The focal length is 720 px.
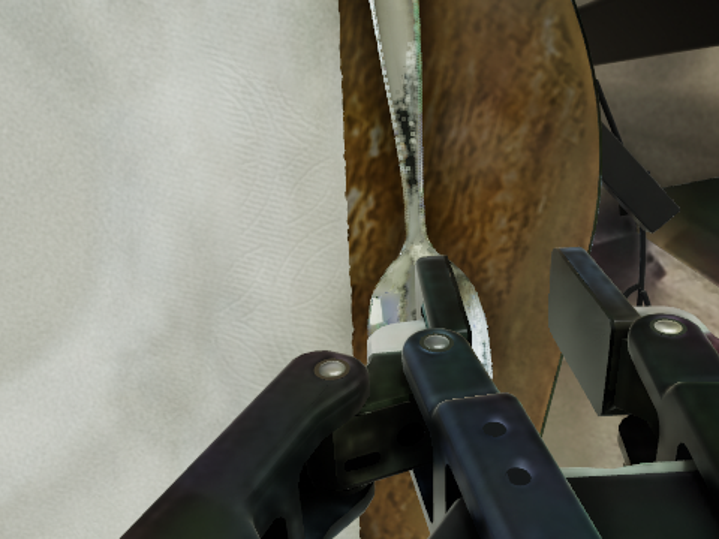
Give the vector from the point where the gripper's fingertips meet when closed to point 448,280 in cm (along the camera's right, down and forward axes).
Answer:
(-1.4, -0.2, -1.9)

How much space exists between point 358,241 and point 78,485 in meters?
0.124

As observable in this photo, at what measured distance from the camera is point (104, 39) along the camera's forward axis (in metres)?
0.213

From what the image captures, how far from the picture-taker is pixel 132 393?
234 millimetres

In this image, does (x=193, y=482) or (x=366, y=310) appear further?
(x=366, y=310)

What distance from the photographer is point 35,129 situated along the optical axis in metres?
0.220

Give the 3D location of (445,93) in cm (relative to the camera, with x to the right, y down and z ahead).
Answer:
(2.7, -5.6, 22.8)

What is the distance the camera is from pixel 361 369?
118 millimetres

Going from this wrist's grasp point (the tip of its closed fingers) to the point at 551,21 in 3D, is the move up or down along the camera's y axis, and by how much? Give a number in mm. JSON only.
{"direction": "up", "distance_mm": 82}

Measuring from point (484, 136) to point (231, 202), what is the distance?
0.274 feet

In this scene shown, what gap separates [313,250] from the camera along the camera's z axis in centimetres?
23.0

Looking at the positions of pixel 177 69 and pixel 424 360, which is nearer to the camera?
pixel 424 360

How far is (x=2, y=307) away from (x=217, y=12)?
117 millimetres

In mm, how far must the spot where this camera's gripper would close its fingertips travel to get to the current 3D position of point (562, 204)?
81

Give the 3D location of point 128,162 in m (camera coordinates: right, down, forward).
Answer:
(-0.072, -0.033, 0.221)

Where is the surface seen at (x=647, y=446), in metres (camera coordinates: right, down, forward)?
(0.052, 0.032, 0.130)

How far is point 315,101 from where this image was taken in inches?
8.75

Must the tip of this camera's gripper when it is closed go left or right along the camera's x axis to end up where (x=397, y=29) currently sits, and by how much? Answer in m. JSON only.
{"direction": "left", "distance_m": 0.021}

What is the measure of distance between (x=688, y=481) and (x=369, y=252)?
0.152m

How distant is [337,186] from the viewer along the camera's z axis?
0.229 m

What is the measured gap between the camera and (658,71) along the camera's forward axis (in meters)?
1.016

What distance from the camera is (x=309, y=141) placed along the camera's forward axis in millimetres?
224

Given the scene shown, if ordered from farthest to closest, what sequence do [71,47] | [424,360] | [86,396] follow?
[86,396], [71,47], [424,360]

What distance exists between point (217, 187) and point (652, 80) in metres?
0.950

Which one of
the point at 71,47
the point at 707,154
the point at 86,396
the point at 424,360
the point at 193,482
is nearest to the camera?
the point at 193,482

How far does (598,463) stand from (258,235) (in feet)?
3.443

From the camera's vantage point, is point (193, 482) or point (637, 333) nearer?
point (193, 482)
